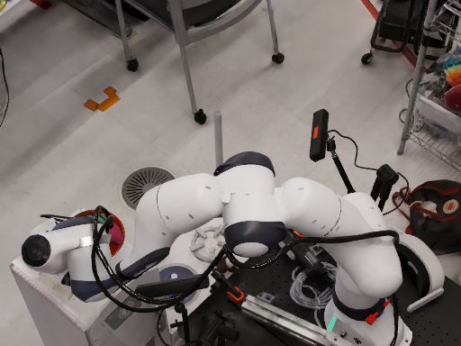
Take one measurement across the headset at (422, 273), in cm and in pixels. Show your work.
True span ≈ 17.6 cm
Opposite edges: (416, 237), (427, 302)
Span in the image = √((427 − 416)² + (302 − 237)²) = 66 px
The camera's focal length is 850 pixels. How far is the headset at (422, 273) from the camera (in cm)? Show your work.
Distance from the camera = focal length × true span ÷ span in the image = 850 × 17.6 ÷ 66 = 226.7 cm
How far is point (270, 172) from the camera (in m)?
1.71
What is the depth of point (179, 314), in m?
2.58
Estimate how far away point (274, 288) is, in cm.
226.0
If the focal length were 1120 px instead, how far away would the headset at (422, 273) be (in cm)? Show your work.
Distance from the camera = focal length × true span ÷ span in the image = 1120 × 17.6 ÷ 66 = 298.7 cm
